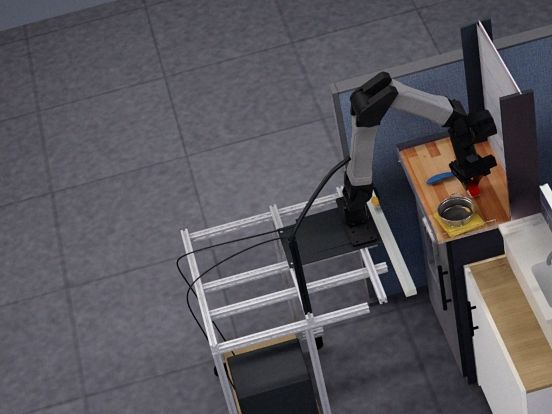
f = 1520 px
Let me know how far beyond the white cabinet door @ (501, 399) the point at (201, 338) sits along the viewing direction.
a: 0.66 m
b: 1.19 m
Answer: a
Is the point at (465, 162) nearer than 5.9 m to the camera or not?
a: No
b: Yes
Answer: b
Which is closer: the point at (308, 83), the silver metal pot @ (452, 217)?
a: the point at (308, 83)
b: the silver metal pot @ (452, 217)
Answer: b
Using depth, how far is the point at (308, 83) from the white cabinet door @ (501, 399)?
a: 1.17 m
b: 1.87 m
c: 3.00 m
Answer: b
